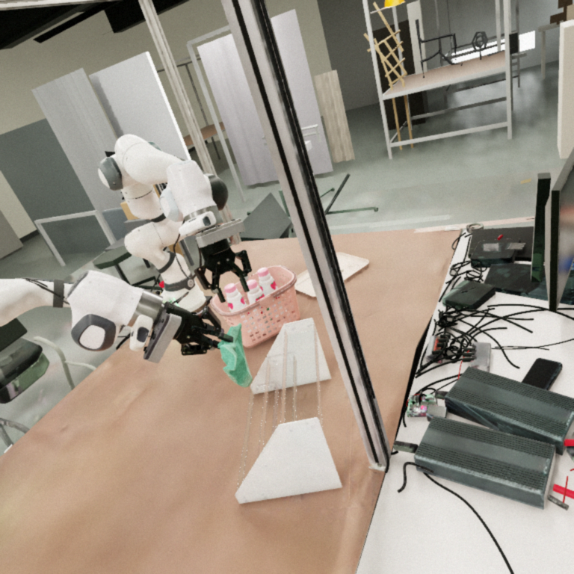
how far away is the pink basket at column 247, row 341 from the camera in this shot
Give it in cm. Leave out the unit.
142.3
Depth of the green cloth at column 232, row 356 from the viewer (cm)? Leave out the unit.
96.6
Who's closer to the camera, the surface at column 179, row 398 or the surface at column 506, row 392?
surface at column 506, row 392
